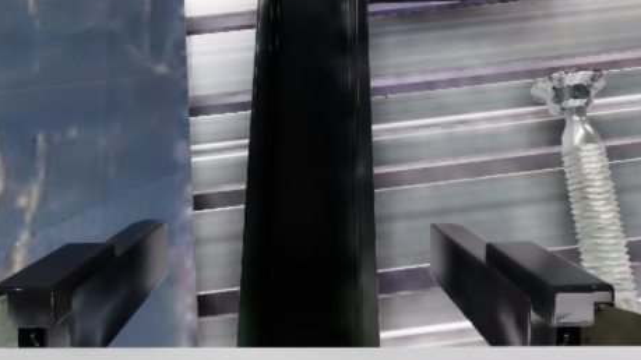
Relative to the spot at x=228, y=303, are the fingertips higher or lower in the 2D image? The fingertips are higher in the 2D image.
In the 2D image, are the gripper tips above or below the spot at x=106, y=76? In the 2D image, the gripper tips are below the spot at x=106, y=76.
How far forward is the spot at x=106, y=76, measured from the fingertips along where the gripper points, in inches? Estimated 2.2 in.
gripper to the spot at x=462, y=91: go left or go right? Easy: right.
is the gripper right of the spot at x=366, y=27 no
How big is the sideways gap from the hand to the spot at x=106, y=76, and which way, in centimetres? 8.3 cm to the left, more or less.
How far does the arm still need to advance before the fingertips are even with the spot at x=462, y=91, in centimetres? That'd be 5.4 cm.
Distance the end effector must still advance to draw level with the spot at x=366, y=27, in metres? 0.040 m in the pointing direction.
